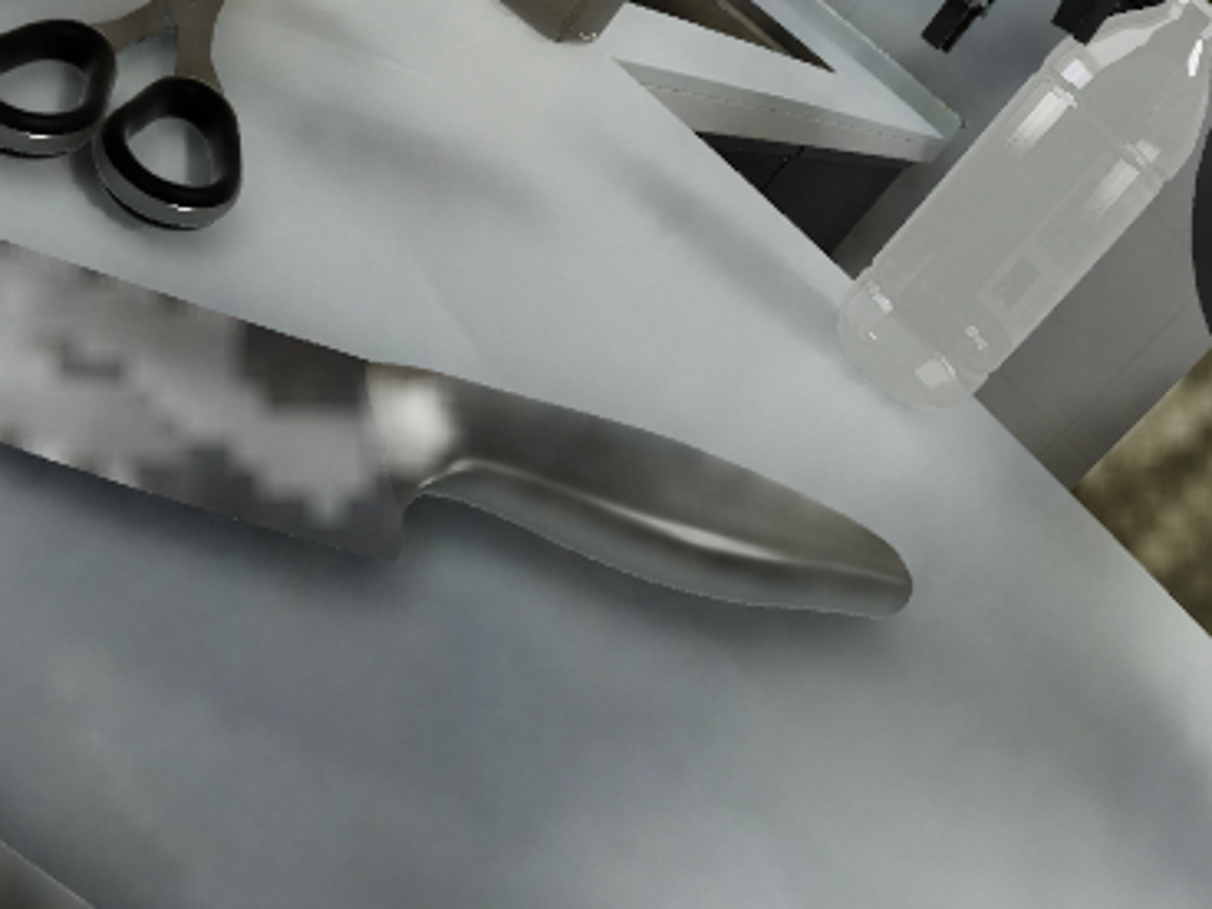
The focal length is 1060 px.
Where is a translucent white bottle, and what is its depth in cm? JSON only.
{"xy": [1065, 159], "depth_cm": 34.8}
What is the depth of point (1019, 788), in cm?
24.2
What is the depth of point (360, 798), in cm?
13.3
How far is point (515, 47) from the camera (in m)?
0.442
